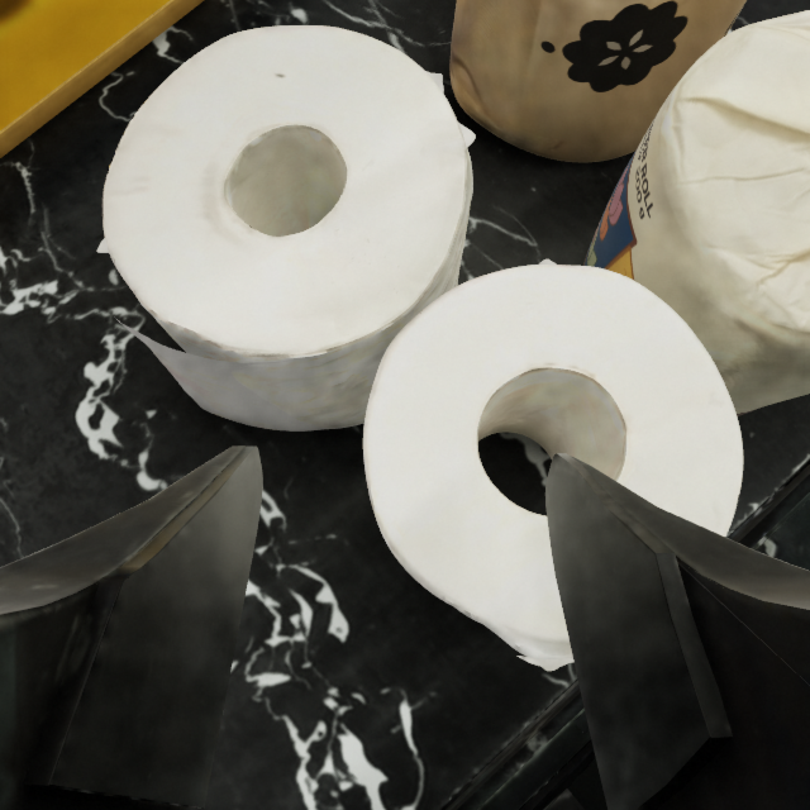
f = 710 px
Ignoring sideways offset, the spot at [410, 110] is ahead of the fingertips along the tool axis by 12.4 cm.
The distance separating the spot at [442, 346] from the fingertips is 6.6 cm.
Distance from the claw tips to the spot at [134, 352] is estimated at 20.7 cm.
